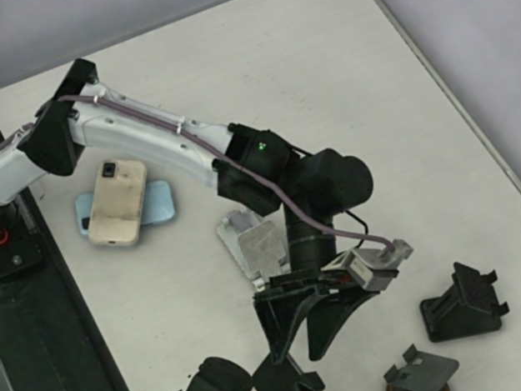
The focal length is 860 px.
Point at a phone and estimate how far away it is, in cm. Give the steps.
Location: (112, 190)
Edge pixels: (93, 198), (142, 205)
Apparent size = sqrt((142 - 93)^2 + (205 - 198)^2) = 49 px
Actual size ≈ 7.7 cm
Distance = focal length * actual size / apparent size = 860 * 7.7 / 49 = 135.1 cm
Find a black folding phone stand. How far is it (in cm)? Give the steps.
Location: (465, 310)
Edge pixels: (419, 307), (495, 292)
Apparent size = sqrt((495 - 419)^2 + (307 - 292)^2) = 77 px
Actual size ≈ 11.9 cm
Distance = focal length * actual size / apparent size = 860 * 11.9 / 77 = 132.9 cm
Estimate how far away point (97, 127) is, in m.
0.955
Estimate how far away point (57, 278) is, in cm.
132.4
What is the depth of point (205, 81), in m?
1.495
